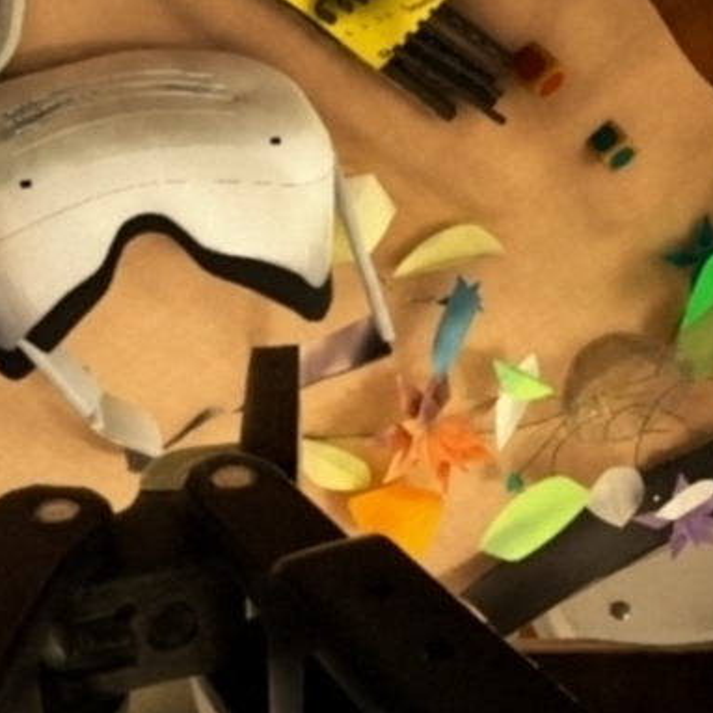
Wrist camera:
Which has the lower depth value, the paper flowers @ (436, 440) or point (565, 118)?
Point (565, 118).

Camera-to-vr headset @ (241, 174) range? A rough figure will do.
43 cm.

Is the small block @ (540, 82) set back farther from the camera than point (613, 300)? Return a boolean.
False

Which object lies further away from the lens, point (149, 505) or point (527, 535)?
Point (527, 535).

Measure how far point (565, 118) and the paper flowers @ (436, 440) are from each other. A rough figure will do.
21 cm.

